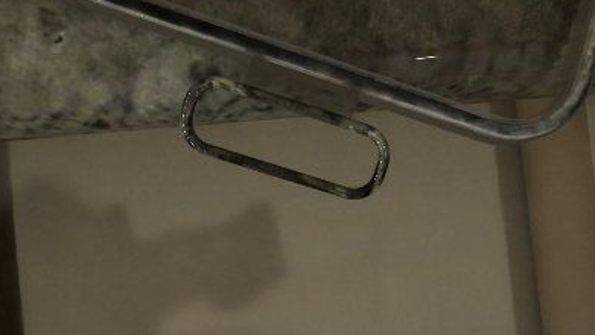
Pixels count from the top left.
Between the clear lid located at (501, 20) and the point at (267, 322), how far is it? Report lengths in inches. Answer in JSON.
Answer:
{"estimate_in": 8.4}
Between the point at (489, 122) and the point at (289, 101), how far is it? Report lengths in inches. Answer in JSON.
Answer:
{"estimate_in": 2.6}
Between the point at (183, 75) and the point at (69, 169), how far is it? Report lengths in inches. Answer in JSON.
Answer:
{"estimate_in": 6.5}
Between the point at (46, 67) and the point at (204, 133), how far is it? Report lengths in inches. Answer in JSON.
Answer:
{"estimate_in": 5.4}
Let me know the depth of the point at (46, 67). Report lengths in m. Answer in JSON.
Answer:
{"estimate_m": 0.173}
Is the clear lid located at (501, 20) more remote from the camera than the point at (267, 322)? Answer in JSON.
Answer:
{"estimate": false}
